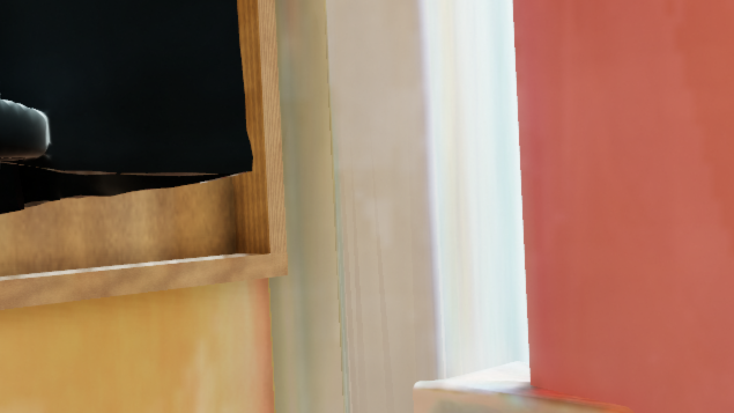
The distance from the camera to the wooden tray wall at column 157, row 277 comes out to 36.9 cm.
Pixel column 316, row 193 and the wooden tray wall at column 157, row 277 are 9.5 cm apart.
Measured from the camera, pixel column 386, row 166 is 43.0 cm away.
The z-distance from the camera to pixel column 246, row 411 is 42.9 cm.
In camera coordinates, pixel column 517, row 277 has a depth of 46.9 cm.
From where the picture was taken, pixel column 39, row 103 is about 20.8 cm away.
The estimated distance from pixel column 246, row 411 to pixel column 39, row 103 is 23.9 cm.
